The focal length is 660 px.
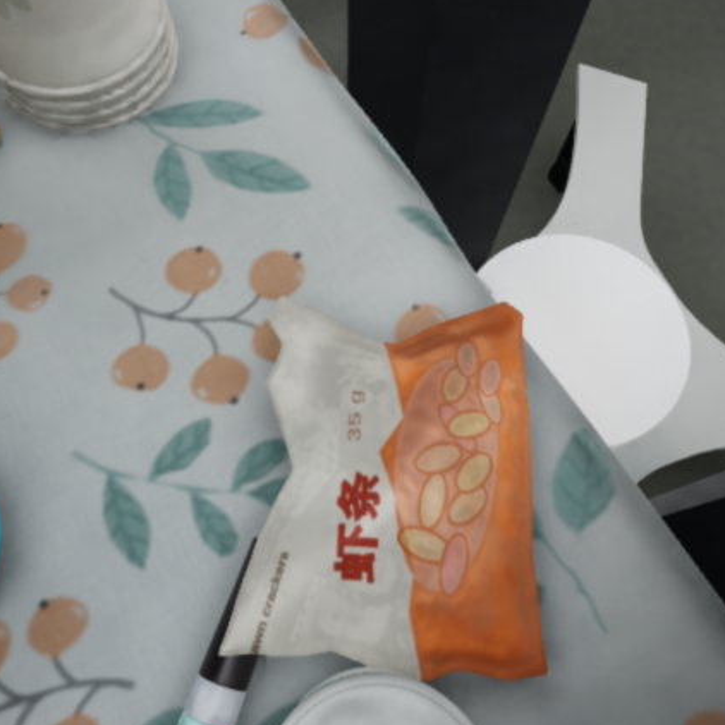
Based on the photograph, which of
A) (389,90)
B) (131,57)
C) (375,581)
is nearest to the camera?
(375,581)

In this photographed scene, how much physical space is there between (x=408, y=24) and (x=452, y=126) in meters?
0.101

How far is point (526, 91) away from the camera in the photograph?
1.947ft

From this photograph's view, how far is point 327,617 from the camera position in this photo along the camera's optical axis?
0.614ft

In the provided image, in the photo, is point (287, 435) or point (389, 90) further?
point (389, 90)

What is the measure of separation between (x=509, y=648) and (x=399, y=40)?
48.0 centimetres

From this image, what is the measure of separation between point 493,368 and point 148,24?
18.3 cm

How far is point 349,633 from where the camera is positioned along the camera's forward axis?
0.188m

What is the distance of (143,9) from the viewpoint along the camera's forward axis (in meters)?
0.251

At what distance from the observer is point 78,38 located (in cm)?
23.6

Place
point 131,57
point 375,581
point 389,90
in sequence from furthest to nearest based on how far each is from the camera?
point 389,90 → point 131,57 → point 375,581

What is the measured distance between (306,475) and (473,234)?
2.124 ft

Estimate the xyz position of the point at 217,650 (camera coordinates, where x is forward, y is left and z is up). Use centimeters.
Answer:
(18.7, 4.3, -8.5)

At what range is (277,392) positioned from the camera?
20.4 centimetres

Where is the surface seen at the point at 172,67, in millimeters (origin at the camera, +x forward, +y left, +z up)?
(279, 79, 121)

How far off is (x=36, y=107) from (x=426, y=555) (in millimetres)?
227

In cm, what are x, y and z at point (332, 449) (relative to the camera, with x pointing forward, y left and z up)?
(19.8, 0.9, -2.7)

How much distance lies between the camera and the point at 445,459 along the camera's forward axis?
197 mm

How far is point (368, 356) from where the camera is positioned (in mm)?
215

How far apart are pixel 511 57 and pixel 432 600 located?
48.1cm

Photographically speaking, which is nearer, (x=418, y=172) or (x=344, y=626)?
(x=344, y=626)

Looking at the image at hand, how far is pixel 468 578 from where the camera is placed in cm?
19.2

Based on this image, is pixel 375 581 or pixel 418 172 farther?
pixel 418 172
